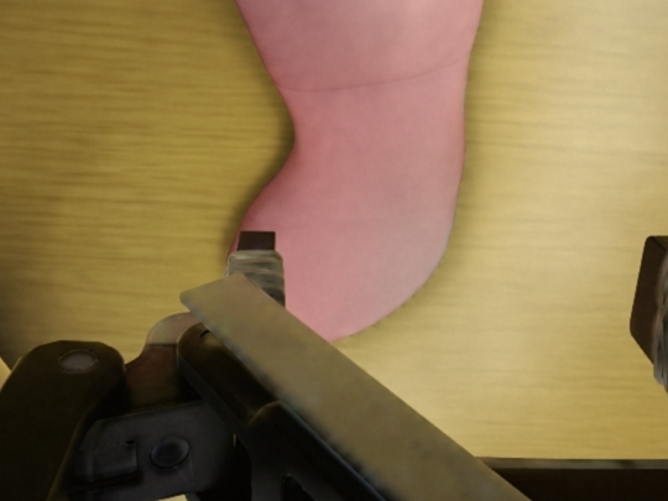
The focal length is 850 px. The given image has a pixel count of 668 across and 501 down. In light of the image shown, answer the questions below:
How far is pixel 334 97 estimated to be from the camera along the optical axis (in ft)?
0.837

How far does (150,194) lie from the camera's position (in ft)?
0.947

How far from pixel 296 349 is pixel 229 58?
0.619 ft

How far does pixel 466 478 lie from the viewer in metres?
0.081

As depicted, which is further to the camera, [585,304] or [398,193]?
[585,304]

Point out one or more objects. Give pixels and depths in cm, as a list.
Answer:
- pink cloth (339, 32): 23.9 cm

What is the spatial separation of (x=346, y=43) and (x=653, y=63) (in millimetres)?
108

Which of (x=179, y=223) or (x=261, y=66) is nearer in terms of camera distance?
(x=261, y=66)

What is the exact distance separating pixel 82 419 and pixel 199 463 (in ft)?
0.072

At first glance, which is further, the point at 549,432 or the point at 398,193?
the point at 549,432

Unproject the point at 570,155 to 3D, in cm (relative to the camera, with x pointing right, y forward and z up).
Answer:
(8.0, 29.2, 3.2)

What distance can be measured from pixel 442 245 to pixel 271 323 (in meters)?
0.183

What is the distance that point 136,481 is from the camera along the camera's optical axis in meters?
0.114

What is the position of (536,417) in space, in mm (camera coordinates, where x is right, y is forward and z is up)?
(78, 335, -65)

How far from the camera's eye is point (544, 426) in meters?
0.337

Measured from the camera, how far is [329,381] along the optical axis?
95 mm

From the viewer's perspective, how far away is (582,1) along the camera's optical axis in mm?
271

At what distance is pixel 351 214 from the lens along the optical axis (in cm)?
27.6
